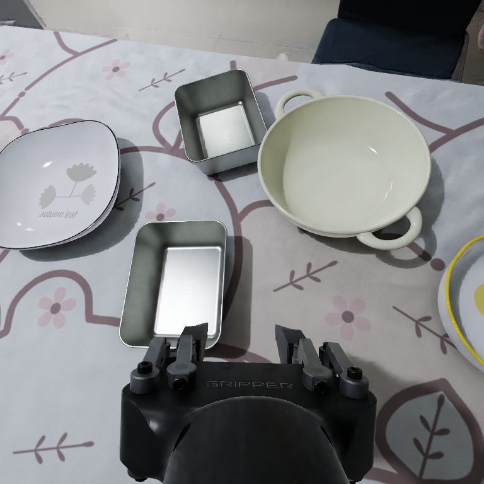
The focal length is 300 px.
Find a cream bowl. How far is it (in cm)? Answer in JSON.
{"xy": [329, 149], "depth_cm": 37.8}
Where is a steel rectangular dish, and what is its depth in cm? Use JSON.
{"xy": [220, 106], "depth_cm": 43.5}
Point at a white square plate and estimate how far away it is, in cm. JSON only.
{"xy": [52, 174], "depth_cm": 43.0}
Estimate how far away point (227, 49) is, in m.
1.59
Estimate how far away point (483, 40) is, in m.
1.29
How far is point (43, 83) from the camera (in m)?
0.52
